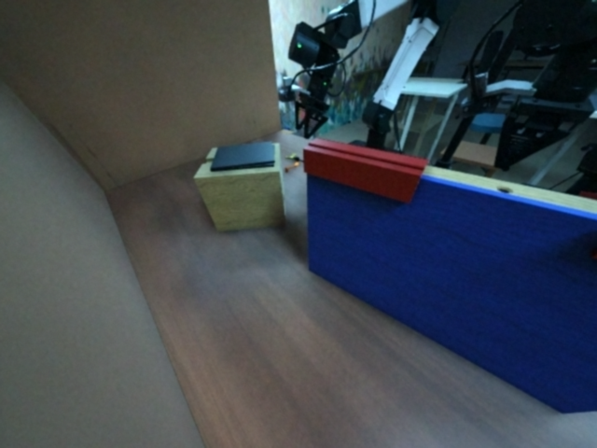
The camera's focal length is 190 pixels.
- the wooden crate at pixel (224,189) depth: 0.402 m
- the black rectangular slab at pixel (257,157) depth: 0.414 m
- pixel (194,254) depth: 0.433 m
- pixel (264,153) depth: 0.427 m
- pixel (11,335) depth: 0.113 m
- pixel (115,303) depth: 0.248 m
